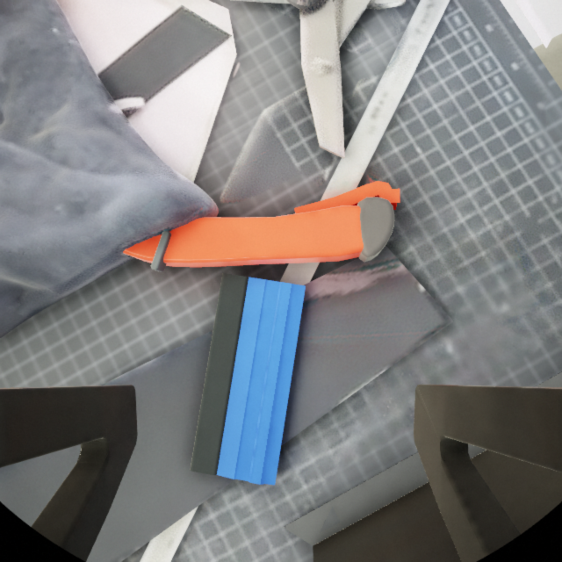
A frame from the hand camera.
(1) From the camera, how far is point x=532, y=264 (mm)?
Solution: Around 188 millimeters.
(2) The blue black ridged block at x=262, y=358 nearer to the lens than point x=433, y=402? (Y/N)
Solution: N.
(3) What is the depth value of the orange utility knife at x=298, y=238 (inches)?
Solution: Around 7.0 inches.
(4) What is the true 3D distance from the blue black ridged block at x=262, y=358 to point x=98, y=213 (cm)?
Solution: Around 10.1 centimeters.
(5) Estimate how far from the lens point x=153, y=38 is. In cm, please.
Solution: Around 20.8 centimeters.
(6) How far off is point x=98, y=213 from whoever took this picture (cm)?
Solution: Around 16.8 centimeters.
